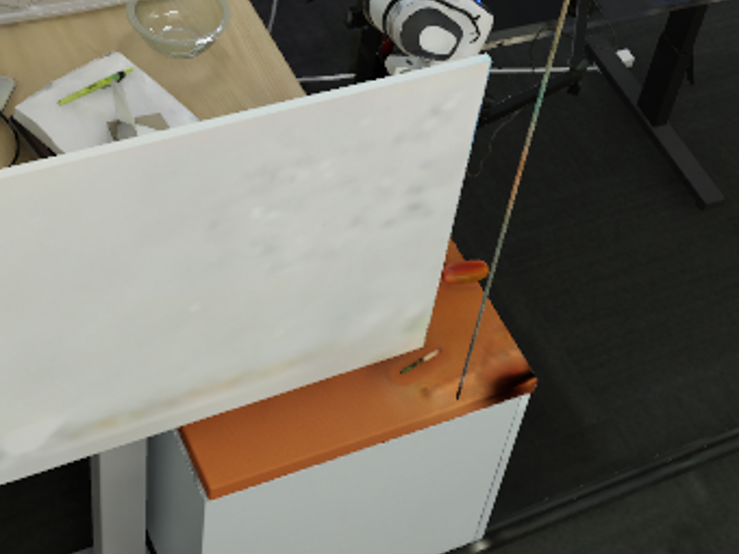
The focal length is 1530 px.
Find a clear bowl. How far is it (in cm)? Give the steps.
Pixel: (194, 16)
Endpoints: (126, 17), (229, 17)
Span in the image = 229 - 126 = 103 px
Physical span: about 17.6 cm
Distance = focal length * physical span / span in the image = 1530 * 17.6 / 103 = 261.4 cm
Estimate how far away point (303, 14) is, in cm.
388.2
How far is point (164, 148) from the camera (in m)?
1.846
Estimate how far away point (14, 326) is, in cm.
195.8
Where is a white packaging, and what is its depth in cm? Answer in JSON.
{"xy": [88, 122], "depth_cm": 248.4}
